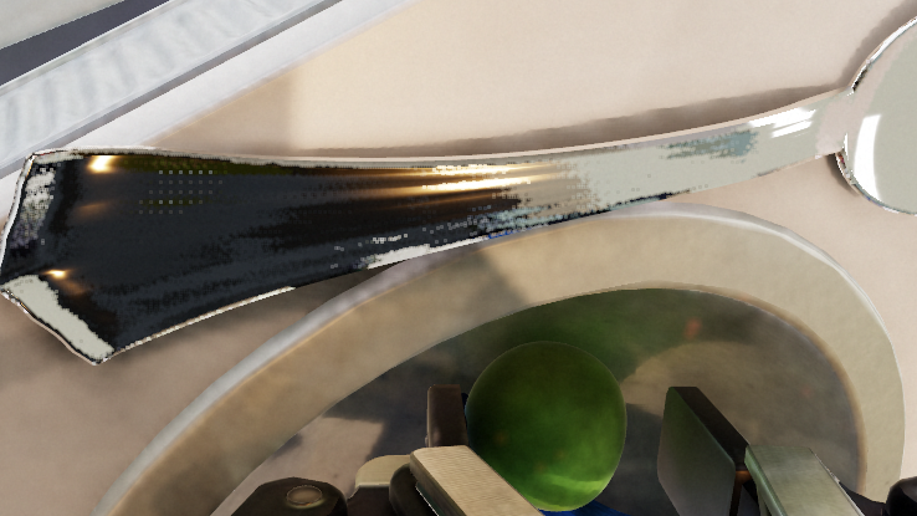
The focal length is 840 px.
What's the image-vertical offset of point (119, 21) from the gripper's line in the wrist camera? Answer in a sentence.
From the hand camera's perspective, point (119, 21) is offset from the gripper centerline by 8.3 centimetres up.
How far do the fingertips need to slide left or right to match up with point (119, 21)? Answer in a sentence.
The horizontal offset in the image from the tool tip to point (119, 21) is 13.4 centimetres left.
remaining TCP advance to point (119, 21)? Answer in a sentence.
In the gripper's forward direction, the gap from the tips to point (119, 21) measures 17.9 centimetres.
